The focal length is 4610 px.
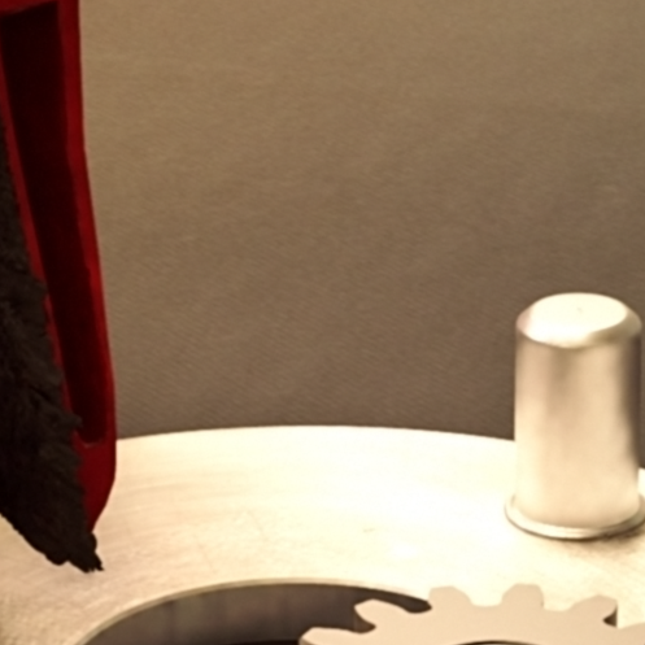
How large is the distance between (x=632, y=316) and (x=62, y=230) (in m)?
0.068

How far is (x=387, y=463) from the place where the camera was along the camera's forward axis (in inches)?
21.72

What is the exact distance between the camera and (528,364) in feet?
1.727

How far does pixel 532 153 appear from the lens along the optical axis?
67.5 cm

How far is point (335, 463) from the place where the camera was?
55.2 centimetres

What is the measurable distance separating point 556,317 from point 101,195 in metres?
0.147

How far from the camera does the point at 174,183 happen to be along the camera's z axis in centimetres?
66.5

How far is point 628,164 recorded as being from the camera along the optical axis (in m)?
0.670

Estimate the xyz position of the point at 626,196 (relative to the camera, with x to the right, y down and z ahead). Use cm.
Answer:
(4.3, -1.8, 65.8)

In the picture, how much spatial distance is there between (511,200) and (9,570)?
0.501 ft

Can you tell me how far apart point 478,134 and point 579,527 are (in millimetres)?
161

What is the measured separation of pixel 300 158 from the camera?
674 mm

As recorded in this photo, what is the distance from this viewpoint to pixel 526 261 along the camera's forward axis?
2.083ft

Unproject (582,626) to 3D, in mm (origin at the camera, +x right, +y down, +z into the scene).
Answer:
(26, 30, 452)

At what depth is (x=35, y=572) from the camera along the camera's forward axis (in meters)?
0.525

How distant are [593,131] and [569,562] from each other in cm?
16.8

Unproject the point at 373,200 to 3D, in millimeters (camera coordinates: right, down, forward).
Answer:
(7, -17, 658)

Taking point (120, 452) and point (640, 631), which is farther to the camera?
point (120, 452)

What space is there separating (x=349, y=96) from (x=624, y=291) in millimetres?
89
